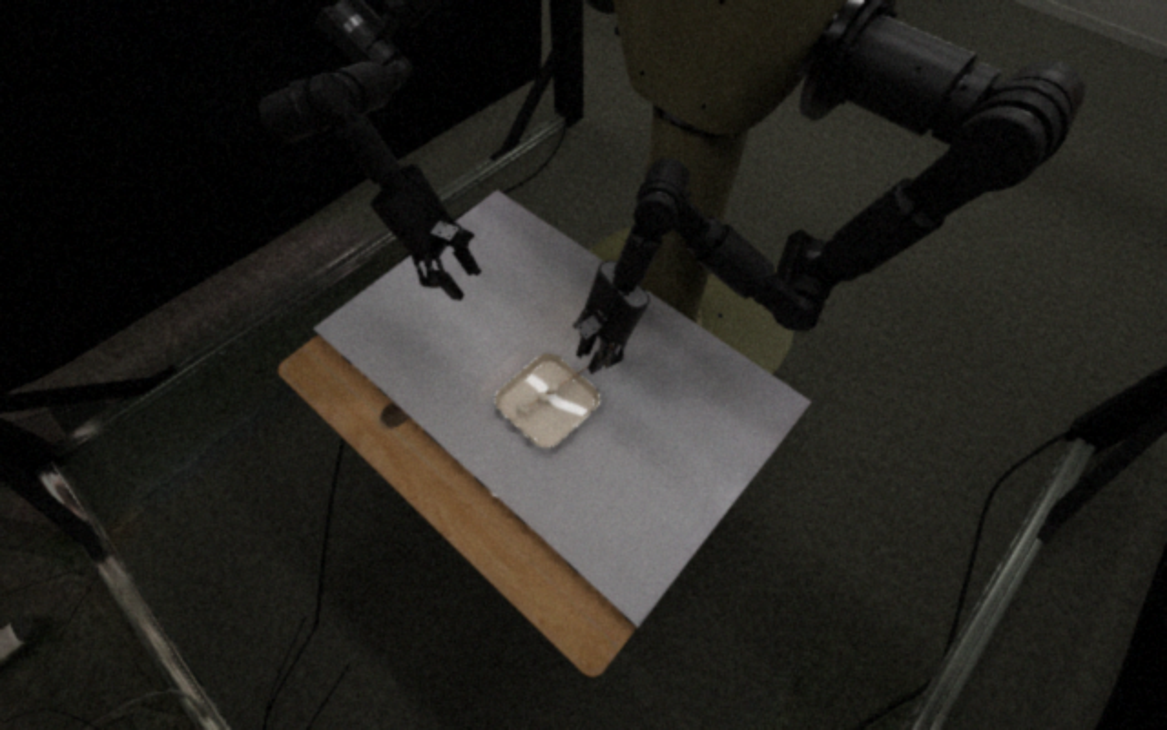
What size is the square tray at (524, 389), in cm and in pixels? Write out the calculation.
Real span ≈ 14.8 cm
Edge pixels: (518, 427), (575, 370)
Span in pixels = √((575 − 518)² + (427 − 370)²) = 81 px
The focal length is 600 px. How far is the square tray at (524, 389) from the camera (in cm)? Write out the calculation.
Depth = focal length × real span ÷ span in pixels = 600 × 14.8 ÷ 81 = 109.6 cm
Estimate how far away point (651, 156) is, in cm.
99.0
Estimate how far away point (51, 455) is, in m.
1.596
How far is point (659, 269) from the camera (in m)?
1.174
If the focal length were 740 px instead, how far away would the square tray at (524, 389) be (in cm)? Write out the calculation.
Depth = focal length × real span ÷ span in pixels = 740 × 14.8 ÷ 81 = 135.2 cm
